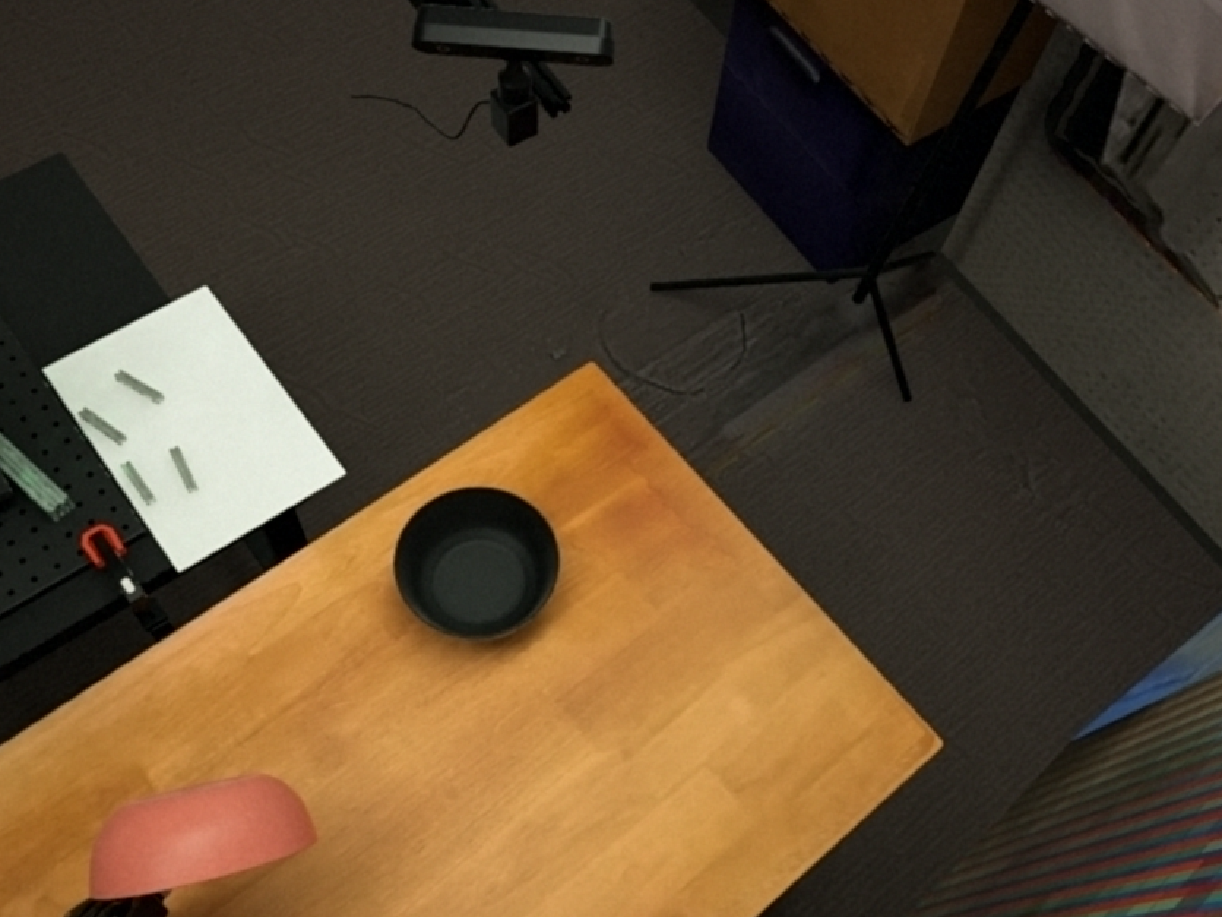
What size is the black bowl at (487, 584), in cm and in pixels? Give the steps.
Real size ≈ 16.9 cm
Opposite edges: (393, 563), (559, 563)
Size in pixels = 559 − 393 = 166 px
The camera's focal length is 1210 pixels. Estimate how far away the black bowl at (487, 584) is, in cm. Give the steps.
Distance = focal length × real size ÷ size in pixels = 1210 × 16.9 ÷ 166 = 123.2 cm
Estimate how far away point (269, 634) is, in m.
1.25
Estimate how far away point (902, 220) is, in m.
2.02
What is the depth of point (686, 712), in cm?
125.9
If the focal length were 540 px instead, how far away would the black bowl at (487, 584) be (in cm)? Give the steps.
Distance = focal length × real size ÷ size in pixels = 540 × 16.9 ÷ 166 = 55.0 cm
